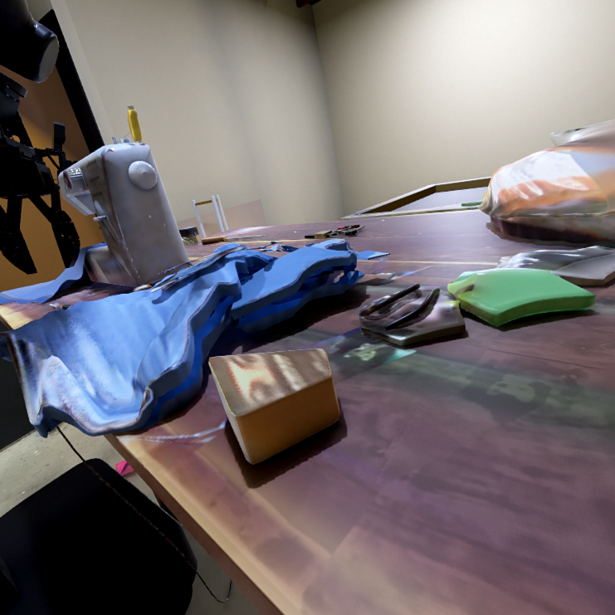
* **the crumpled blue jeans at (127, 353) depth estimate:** 32.7cm
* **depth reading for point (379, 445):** 19.9cm
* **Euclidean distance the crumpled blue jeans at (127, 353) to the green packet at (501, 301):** 33.6cm
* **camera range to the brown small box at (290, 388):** 20.6cm
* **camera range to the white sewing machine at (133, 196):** 66.3cm
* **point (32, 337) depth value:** 32.1cm
